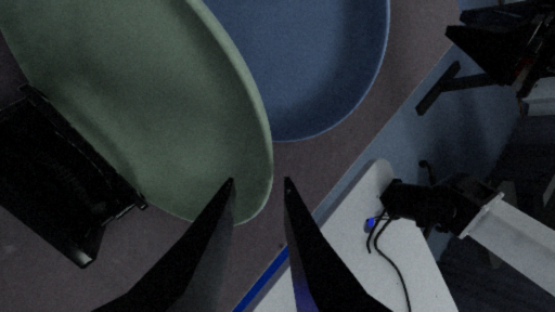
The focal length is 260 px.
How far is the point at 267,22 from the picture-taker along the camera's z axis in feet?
0.73

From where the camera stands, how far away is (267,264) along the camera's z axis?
342mm

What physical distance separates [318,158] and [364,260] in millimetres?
209

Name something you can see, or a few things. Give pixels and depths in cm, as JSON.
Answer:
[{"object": "black plate rack", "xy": [51, 192], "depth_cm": 19.6}]

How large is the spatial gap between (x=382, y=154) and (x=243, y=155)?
1630mm

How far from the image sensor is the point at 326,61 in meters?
0.22

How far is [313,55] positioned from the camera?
0.23 metres

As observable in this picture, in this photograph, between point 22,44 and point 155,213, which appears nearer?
point 22,44

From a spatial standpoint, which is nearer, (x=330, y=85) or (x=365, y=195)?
(x=330, y=85)

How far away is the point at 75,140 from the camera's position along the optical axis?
168 mm

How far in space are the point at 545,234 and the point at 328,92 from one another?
319 millimetres

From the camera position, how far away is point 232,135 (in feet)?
0.55

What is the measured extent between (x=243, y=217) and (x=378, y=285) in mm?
405

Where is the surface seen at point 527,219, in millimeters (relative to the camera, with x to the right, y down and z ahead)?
(313, 79, 327)

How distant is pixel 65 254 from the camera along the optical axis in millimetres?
168

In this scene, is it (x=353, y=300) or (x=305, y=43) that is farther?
(x=305, y=43)

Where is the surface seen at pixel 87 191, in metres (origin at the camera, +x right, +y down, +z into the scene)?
(-0.164, 0.030, 0.225)

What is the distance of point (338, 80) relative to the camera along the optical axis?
22.8 cm
